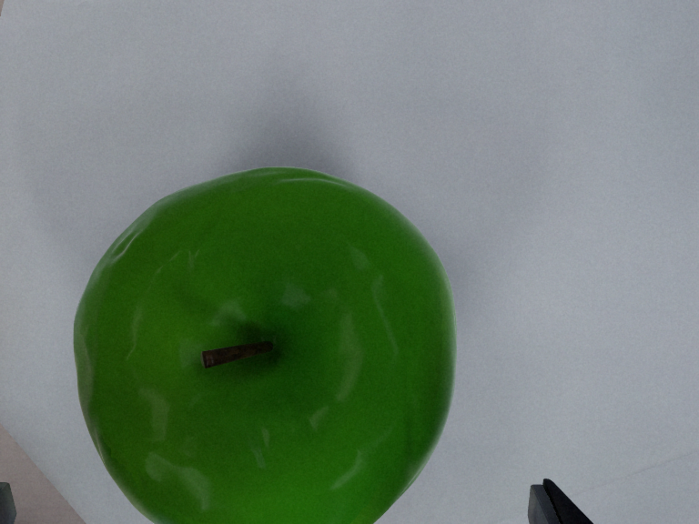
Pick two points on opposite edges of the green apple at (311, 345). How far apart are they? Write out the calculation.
Actual span: about 7.0 cm
Edges: (73, 345), (456, 345)
Apparent span = 456 - 73 = 383 px
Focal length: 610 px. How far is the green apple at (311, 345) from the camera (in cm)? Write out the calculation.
Depth = focal length * actual span / apparent span = 610 * 7.0 / 383 = 11.1 cm
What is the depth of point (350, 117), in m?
0.160
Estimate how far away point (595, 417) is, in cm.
20.2
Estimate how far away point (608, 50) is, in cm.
15.6
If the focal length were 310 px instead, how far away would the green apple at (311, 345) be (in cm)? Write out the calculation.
Depth = focal length * actual span / apparent span = 310 * 7.0 / 383 = 5.7 cm
